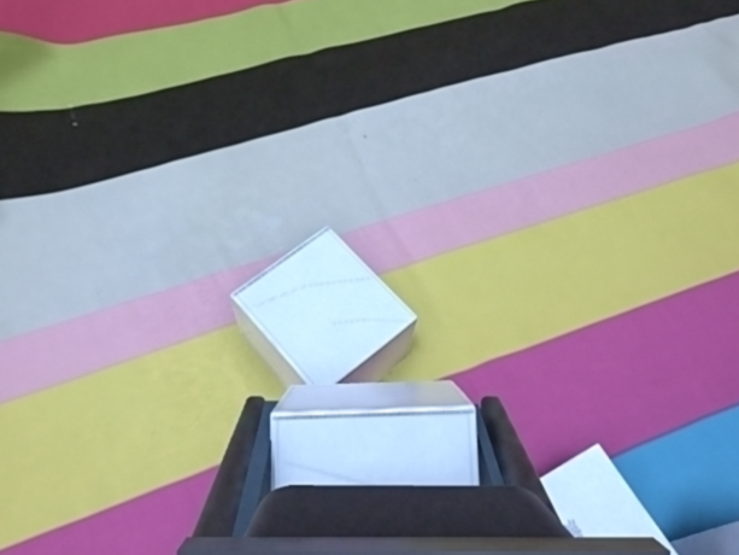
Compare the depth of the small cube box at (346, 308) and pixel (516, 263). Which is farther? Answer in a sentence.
That's pixel (516, 263).
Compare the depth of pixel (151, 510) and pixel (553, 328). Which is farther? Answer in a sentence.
That's pixel (553, 328).
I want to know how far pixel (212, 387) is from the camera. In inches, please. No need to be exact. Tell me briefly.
Estimated at 8 in.
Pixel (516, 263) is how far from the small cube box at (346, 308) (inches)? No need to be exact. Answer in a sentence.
That's roughly 3 in.
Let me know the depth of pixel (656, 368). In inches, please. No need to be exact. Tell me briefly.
Maybe 9 in.
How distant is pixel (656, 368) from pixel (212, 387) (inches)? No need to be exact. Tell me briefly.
Straight line: 6 in.
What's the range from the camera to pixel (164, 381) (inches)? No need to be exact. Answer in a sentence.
Its depth is about 8 in.
